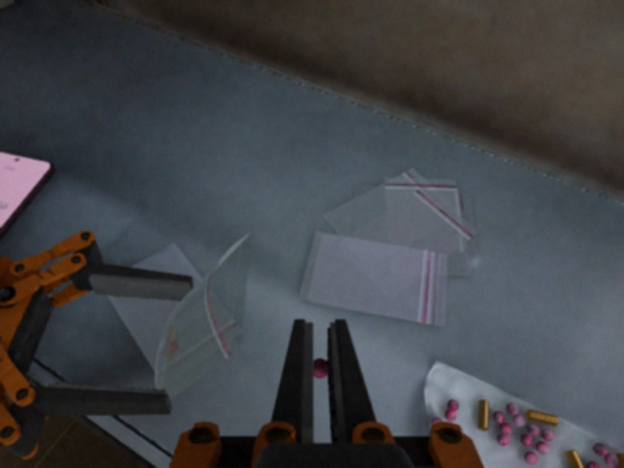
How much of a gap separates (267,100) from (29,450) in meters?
0.396

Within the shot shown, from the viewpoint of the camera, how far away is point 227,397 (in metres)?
0.336

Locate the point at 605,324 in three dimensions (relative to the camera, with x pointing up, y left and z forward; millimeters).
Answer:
(-71, -228, 371)

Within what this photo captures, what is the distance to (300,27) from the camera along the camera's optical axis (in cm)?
74.0

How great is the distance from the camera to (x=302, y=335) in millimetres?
177

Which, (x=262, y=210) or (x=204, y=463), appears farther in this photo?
(x=262, y=210)

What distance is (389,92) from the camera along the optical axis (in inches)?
29.13

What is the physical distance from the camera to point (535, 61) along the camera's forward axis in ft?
1.944

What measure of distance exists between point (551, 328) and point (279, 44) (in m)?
0.616

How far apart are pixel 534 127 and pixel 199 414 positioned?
1.881ft

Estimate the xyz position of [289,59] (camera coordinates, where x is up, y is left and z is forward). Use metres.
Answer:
(0.293, 0.038, 0.797)

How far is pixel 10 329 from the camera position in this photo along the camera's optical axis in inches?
10.70

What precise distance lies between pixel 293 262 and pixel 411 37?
0.417 meters

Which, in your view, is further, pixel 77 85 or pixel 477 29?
pixel 477 29

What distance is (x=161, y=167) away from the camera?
46.9 centimetres

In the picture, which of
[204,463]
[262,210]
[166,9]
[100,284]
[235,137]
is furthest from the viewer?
[166,9]

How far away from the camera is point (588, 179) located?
0.671 meters
